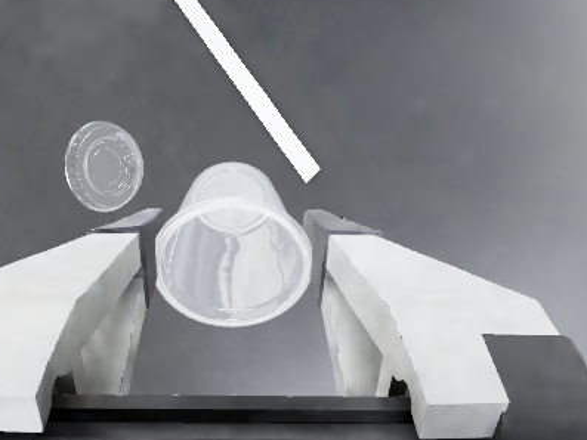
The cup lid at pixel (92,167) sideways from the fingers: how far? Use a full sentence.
Relative to the jaws, the side-to-side position of the cup lid at pixel (92,167) is 7.6 cm to the left.
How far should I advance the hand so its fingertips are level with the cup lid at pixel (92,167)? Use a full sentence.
In the gripper's forward direction, the gap from the tips to the cup lid at pixel (92,167) measures 14.3 cm.
